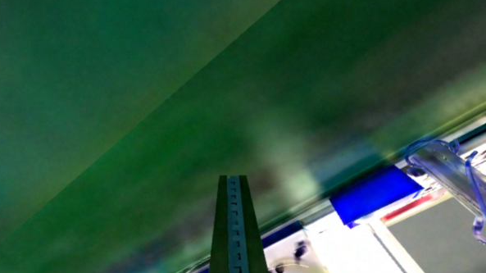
Work out how far the gripper fingertips are from the small blue bin at pixel (381, 193).
A: 0.135 metres
B: 0.244 metres
C: 0.075 metres
D: 0.441 metres
D
Is the spot at pixel (366, 187) less than 0.75 metres away from the gripper tips or not?
A: Yes
B: No
A
Tell me the sideways distance I'd have to cover to line up with the spot at pixel (369, 202).
A: right: 0.290 metres
B: left: 0.290 metres
A
